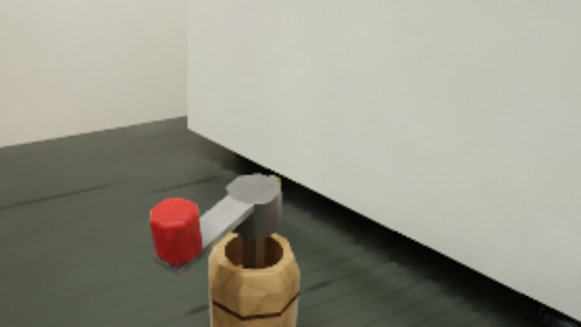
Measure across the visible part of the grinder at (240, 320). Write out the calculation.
True span ~ 4.4 cm
Endpoints: (210, 320), (295, 320)
Span in pixels = 295 - 210 = 85 px
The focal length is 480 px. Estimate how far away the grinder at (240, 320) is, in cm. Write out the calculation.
Distance from the camera = focal length * true span / span in pixels = 480 * 4.4 / 85 = 24.8 cm
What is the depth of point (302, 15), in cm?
36.0
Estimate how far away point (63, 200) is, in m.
0.461
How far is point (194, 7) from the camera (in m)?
0.464
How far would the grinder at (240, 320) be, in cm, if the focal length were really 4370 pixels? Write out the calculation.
Distance from the camera = focal length * true span / span in pixels = 4370 * 4.4 / 85 = 226.2 cm
